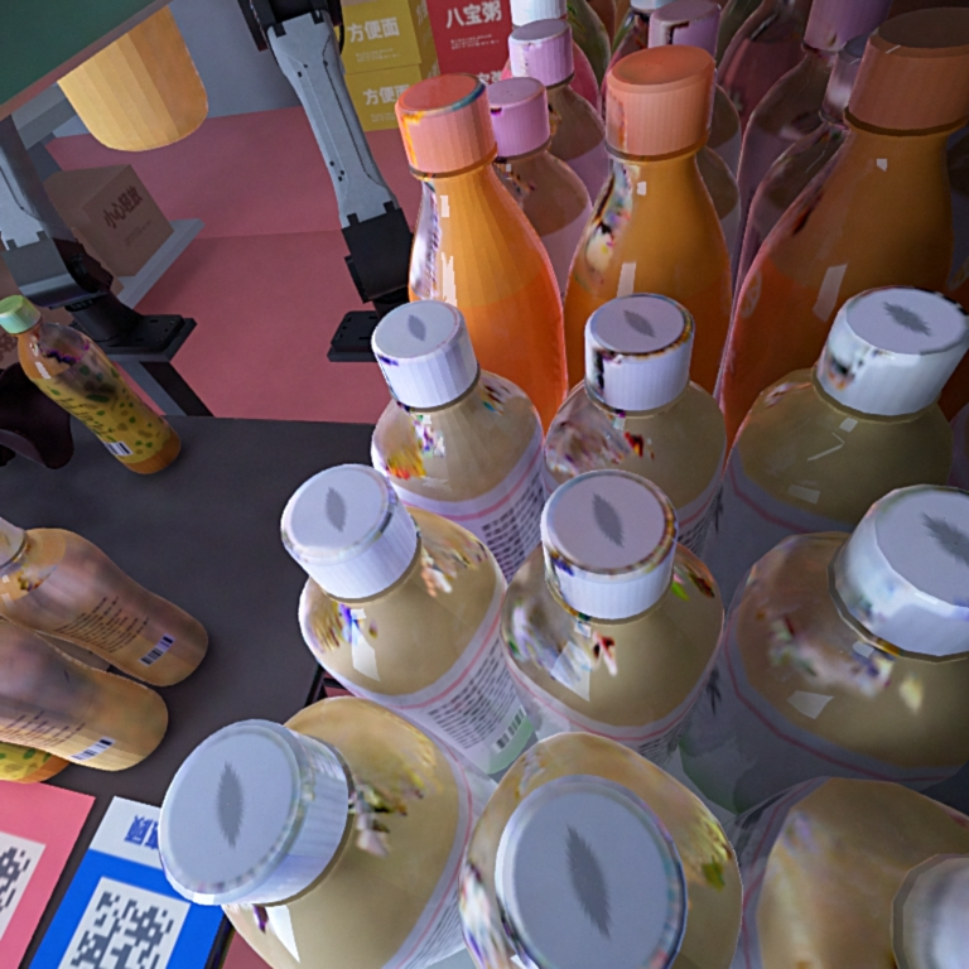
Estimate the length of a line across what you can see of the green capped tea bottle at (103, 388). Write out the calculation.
Real size ≈ 6.1 cm
Opposite edges: (75, 417), (119, 373)
Size in pixels = √((119 − 75)² + (417 − 373)²) = 62 px
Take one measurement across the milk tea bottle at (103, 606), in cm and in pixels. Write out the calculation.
Real size ≈ 6.2 cm
Opposite edges: (85, 648), (120, 569)
Size in pixels = √((120 − 85)² + (648 − 569)²) = 86 px
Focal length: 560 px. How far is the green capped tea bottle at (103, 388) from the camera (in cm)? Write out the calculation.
Depth = focal length × real size / size in pixels = 560 × 6.1 / 62 = 55.1 cm
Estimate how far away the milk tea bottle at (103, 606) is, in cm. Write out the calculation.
Depth = focal length × real size / size in pixels = 560 × 6.2 / 86 = 40.4 cm
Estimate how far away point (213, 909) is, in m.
0.388
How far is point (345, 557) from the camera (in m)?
0.130
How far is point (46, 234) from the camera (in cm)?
68.1
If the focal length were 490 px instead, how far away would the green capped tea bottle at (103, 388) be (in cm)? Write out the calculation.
Depth = focal length × real size / size in pixels = 490 × 6.1 / 62 = 48.2 cm
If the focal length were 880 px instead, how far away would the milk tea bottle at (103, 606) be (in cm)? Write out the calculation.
Depth = focal length × real size / size in pixels = 880 × 6.2 / 86 = 63.4 cm
